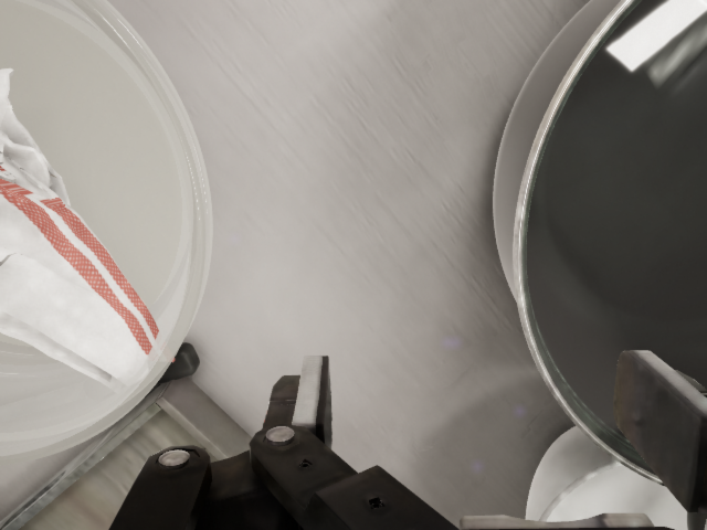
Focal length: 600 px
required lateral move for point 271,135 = left
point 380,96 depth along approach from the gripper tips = 7.4 in
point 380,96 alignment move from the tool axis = 0.6 in left, 2.8 in up
